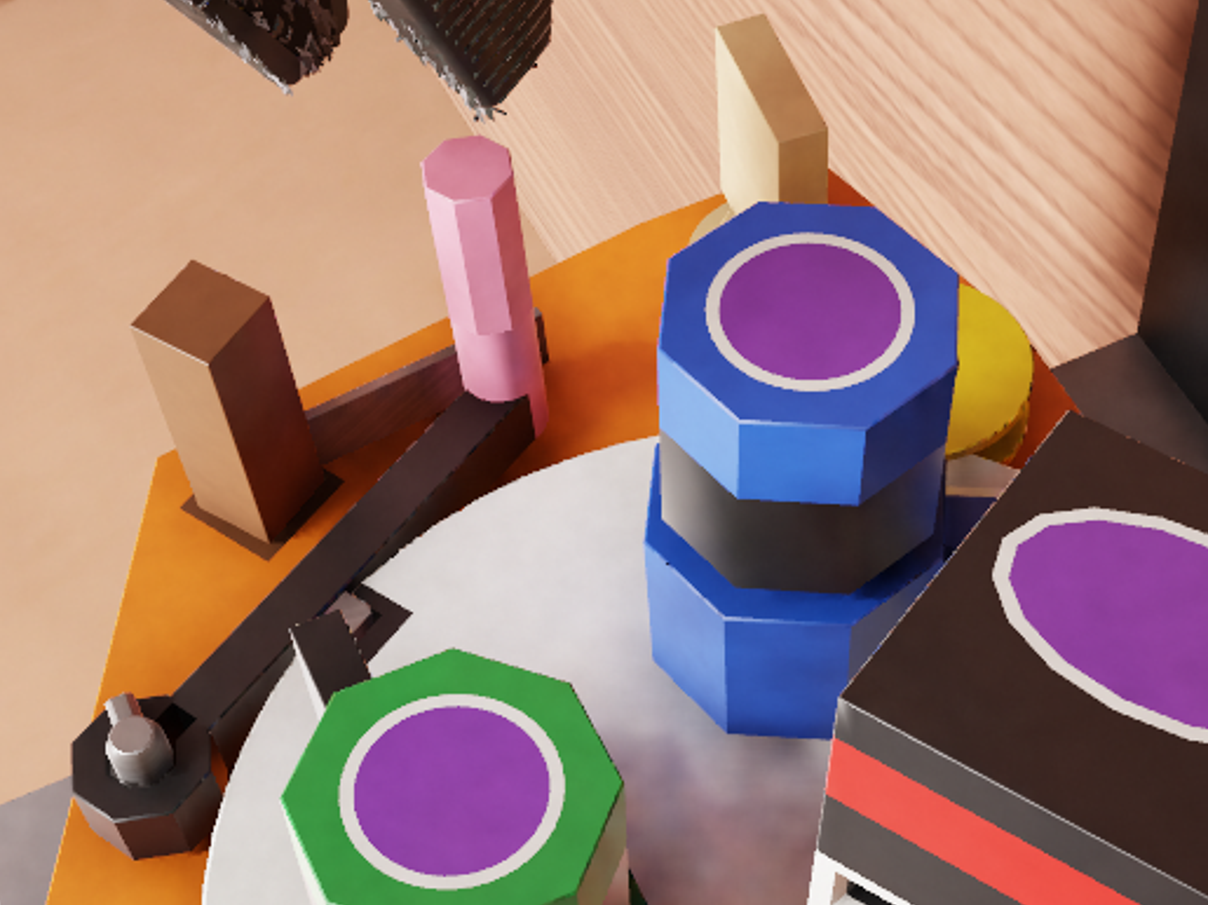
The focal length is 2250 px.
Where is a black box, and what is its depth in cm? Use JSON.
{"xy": [1068, 753], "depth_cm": 19.7}
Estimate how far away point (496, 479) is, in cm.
33.9
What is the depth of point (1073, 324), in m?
0.450
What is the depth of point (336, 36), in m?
0.293
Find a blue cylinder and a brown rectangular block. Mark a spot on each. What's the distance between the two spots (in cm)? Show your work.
Blue cylinder: at (852, 388), depth ≈ 25.3 cm
Brown rectangular block: at (207, 324), depth ≈ 30.5 cm
Difference across the image ≈ 8.4 cm
Depth difference = 30.5 - 25.3 = 5.2 cm
Straight-line distance = √(difference across the image² + depth difference²) = √(8.4² + 5.2²) = 9.9 cm
